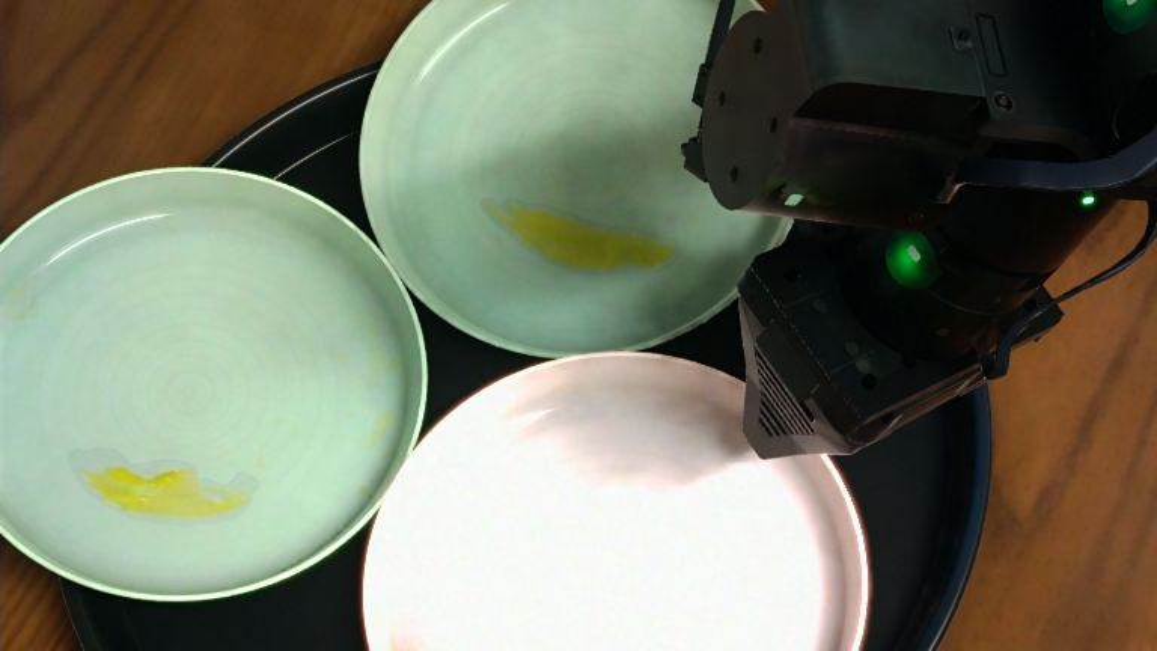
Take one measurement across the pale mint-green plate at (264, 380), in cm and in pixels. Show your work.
Real span ~ 17.8 cm
Opposite edges: (213, 168), (213, 598)
Span in pixels = 598 - 168 = 430 px
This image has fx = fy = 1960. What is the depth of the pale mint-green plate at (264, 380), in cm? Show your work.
Depth = focal length * real span / span in pixels = 1960 * 17.8 / 430 = 81.1 cm
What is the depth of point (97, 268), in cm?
79.3
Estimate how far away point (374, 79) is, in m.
0.84
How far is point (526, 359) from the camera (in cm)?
78.9
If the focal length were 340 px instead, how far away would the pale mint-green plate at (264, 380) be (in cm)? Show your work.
Depth = focal length * real span / span in pixels = 340 * 17.8 / 430 = 14.1 cm
